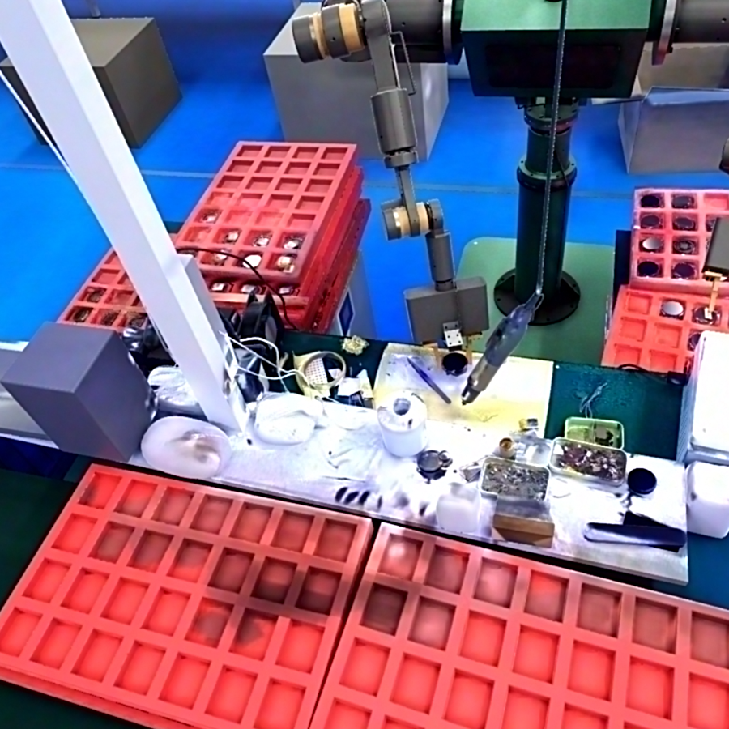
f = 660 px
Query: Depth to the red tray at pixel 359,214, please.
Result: About 172.1 centimetres.
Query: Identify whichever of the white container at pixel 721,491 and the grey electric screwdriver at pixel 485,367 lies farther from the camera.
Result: The grey electric screwdriver.
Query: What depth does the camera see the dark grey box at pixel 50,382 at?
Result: About 98.3 centimetres.
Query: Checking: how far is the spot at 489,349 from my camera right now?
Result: About 106.8 centimetres.
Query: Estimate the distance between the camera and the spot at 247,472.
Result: About 109.0 centimetres.
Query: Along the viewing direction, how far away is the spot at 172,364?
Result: About 123.4 centimetres.
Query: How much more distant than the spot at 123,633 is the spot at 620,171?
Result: About 173.5 centimetres.
